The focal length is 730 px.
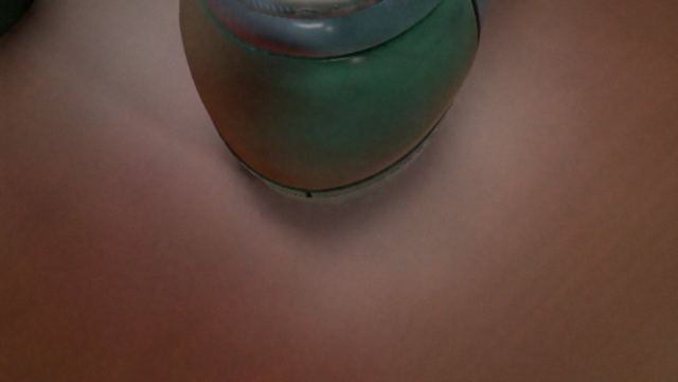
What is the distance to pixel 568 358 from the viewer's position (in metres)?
0.214

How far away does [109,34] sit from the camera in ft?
0.748

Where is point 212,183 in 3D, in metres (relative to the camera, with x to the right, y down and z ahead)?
(-0.038, -0.002, 0.222)

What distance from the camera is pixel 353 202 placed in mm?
221

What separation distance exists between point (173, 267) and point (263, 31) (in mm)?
116

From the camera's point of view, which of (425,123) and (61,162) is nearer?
(425,123)

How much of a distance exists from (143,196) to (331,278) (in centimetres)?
6.2

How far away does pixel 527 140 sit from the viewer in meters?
0.222

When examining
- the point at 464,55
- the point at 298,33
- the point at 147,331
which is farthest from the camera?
the point at 147,331

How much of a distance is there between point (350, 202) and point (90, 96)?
8.7 centimetres

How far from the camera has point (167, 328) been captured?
0.711ft

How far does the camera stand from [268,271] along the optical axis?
21.8 cm

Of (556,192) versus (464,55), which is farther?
(556,192)

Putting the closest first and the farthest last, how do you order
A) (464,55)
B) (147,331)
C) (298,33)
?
(298,33), (464,55), (147,331)

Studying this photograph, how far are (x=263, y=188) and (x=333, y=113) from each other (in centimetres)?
8.5

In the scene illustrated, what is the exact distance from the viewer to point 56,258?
0.721ft

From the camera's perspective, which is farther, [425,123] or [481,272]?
[481,272]

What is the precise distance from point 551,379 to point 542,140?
71 millimetres

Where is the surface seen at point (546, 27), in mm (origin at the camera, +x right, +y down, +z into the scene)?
(64, -51, 226)

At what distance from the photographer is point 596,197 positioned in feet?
0.721

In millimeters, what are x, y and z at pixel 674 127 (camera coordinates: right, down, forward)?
(102, -19, 222)

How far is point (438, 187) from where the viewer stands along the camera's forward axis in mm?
221

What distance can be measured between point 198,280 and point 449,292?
0.075 m
